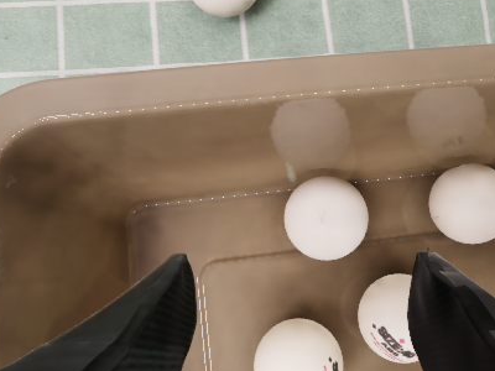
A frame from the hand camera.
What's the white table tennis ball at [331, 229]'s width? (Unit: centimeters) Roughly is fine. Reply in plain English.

The real width of the white table tennis ball at [331, 229] is roughly 4cm.

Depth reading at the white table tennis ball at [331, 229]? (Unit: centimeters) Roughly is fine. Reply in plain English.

The distance from the camera to the white table tennis ball at [331, 229] comes out to 20cm.

